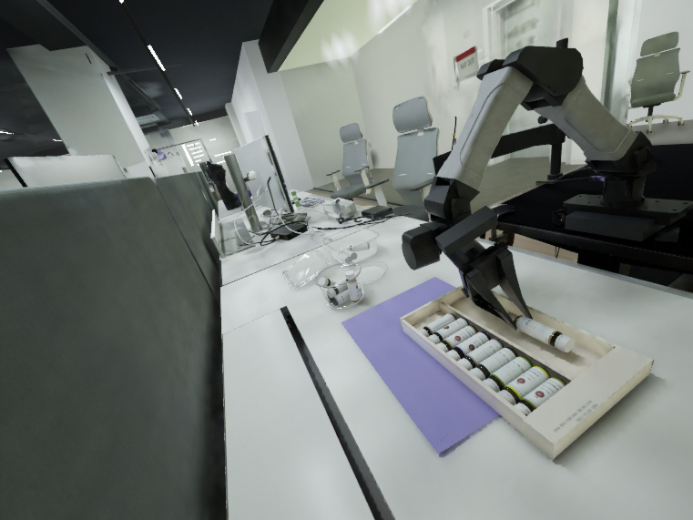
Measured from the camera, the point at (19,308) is 22.2 centimetres away.
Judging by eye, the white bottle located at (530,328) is 43.3 centimetres from the camera.
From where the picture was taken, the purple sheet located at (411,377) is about 44.7 centimetres away.
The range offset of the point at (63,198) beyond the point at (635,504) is 8.1 centimetres.
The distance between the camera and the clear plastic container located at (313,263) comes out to 89.5 centimetres.
